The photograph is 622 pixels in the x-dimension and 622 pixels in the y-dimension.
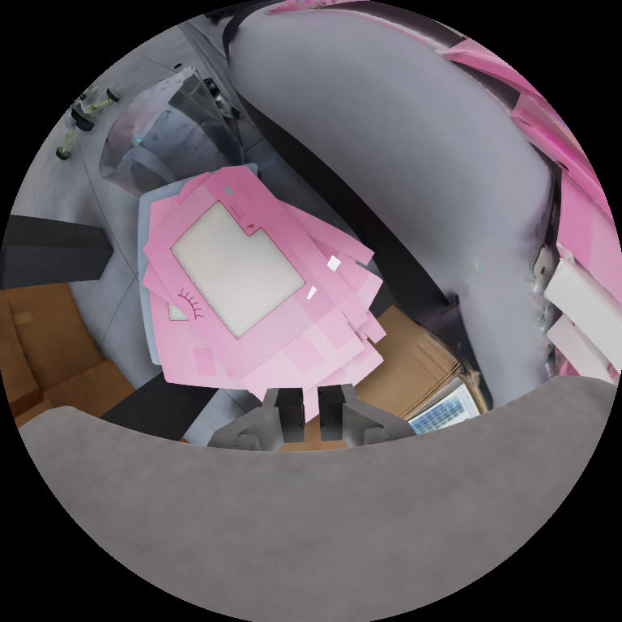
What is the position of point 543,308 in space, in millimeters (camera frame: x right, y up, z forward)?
(191, 2, 105)

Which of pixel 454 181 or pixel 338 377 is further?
pixel 338 377

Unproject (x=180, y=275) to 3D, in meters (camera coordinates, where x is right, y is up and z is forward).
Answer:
(-0.172, 0.046, 0.249)

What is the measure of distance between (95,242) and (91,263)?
71 millimetres

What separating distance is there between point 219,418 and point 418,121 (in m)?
0.797

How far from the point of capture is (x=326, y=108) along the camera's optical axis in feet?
0.382

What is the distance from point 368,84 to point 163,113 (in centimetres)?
41.5

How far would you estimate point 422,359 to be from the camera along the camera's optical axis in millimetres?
264

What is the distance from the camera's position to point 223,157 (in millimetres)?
405

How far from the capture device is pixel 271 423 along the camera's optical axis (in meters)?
0.067

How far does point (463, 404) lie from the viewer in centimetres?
24.0

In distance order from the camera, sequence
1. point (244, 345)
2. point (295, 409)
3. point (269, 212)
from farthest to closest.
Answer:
point (244, 345), point (269, 212), point (295, 409)

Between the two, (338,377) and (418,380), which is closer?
(418,380)

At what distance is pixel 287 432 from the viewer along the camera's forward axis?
2.85 inches

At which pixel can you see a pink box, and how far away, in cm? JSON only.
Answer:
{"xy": [368, 284], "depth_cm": 26.0}

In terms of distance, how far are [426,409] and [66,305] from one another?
1.207 m

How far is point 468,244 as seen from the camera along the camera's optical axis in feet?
0.422

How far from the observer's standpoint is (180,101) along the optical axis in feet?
0.750
